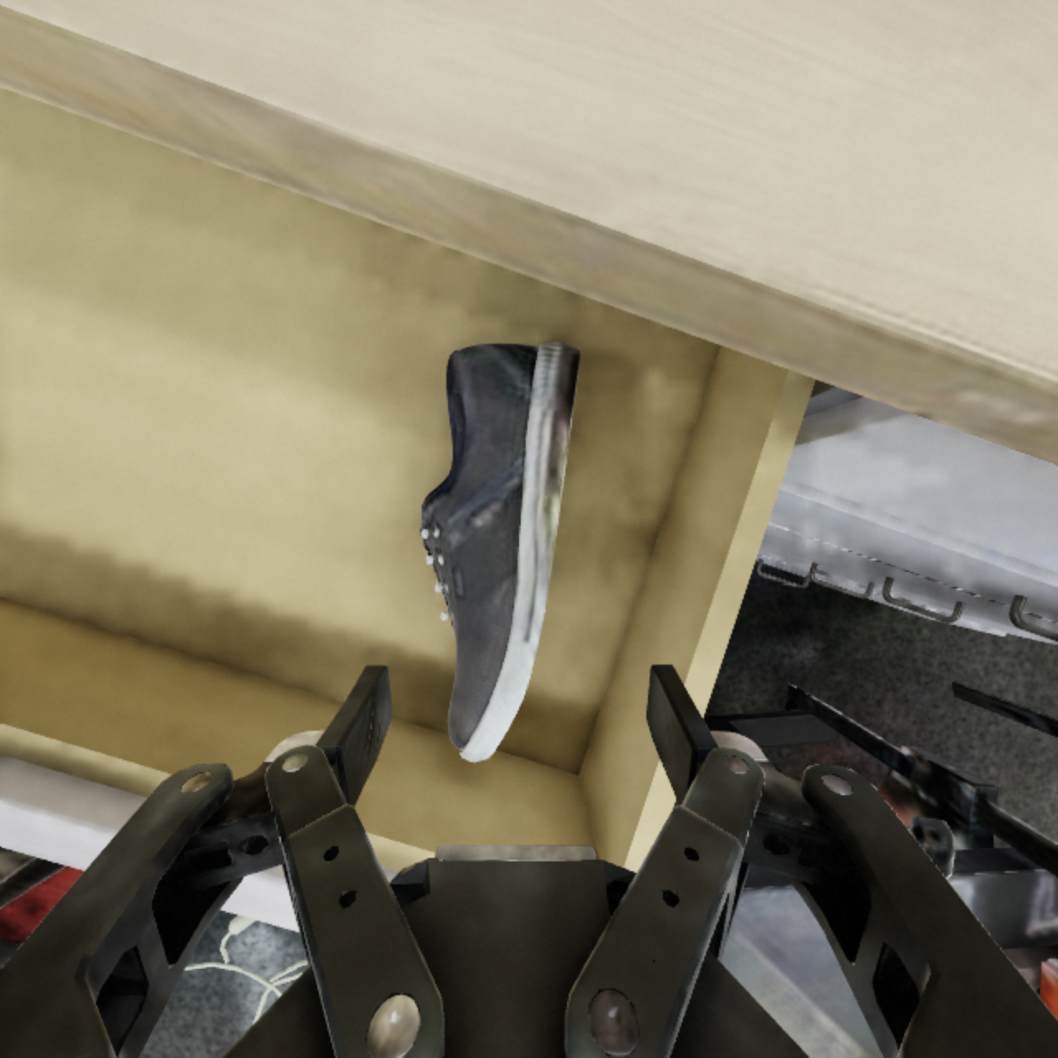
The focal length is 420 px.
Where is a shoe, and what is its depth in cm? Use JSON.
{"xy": [498, 392], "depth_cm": 22.8}
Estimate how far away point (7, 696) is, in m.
0.20
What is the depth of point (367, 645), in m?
0.28
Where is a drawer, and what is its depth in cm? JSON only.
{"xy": [815, 518], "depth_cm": 37.5}
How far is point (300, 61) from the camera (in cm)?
11.7
